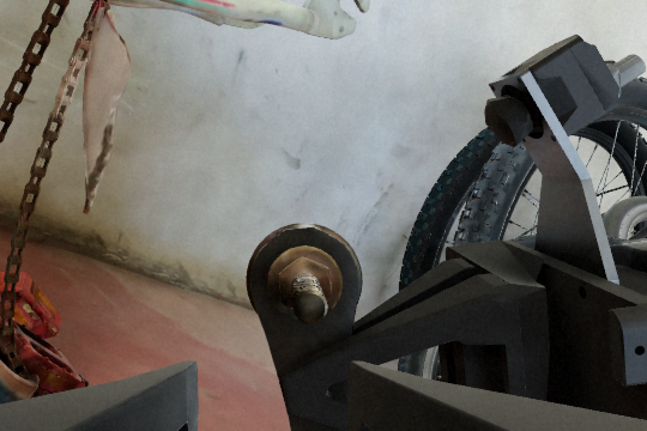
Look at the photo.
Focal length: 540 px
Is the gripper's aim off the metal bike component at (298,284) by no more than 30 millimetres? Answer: yep
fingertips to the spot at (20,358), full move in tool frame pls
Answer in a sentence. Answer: The gripper should go 183 millimetres to the left, 125 millimetres down and 270 millimetres forward.
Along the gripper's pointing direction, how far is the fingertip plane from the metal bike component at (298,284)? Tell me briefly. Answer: Still 52 millimetres.
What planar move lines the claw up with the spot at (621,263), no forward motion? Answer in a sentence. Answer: 122 millimetres to the right and 6 millimetres up should do it.
